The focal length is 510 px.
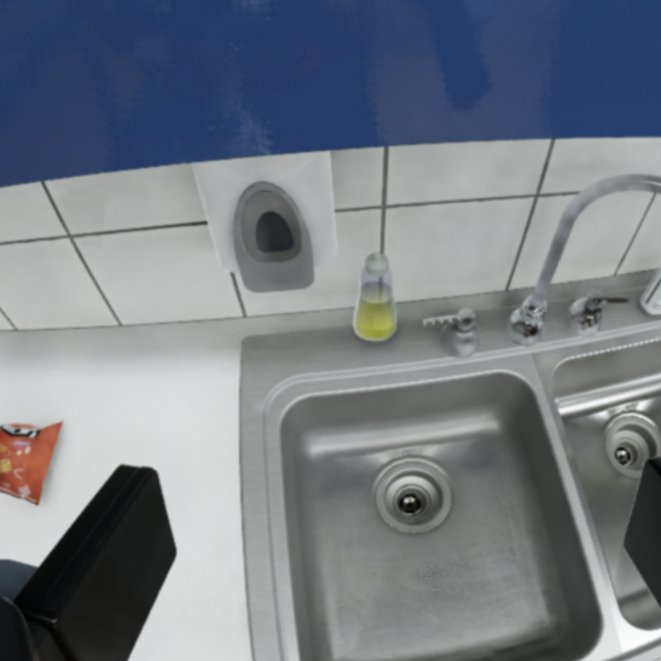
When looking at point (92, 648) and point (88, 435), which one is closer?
point (92, 648)

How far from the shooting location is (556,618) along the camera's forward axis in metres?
0.597

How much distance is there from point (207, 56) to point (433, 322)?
0.619 m

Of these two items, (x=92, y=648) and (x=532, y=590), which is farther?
(x=532, y=590)

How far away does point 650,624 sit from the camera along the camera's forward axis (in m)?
0.510

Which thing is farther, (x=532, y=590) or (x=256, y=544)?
(x=532, y=590)

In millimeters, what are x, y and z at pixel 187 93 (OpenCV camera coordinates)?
(-25, -39, 78)

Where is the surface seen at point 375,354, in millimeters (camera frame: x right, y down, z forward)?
(62, 34, 721)

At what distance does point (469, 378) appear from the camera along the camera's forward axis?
70.9 centimetres

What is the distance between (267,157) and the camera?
415mm

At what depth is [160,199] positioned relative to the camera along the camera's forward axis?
0.564 m

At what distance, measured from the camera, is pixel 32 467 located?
0.603 metres

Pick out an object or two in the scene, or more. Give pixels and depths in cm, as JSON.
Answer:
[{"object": "clear pump soap bottle", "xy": [660, 290], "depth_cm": 67.4}, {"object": "dispenser", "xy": [277, 236], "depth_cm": 47.6}, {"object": "faucet spout", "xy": [609, 183], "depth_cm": 46.3}, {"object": "orange snack bag", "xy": [9, 452], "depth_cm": 58.2}, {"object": "yellow dish soap bottle", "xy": [377, 290], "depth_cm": 64.3}]

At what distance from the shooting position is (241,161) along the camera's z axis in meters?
0.416

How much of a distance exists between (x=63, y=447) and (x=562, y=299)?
781 mm

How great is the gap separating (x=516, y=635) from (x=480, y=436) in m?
0.316

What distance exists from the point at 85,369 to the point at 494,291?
64.3 cm

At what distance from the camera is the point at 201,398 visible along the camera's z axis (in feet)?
2.297
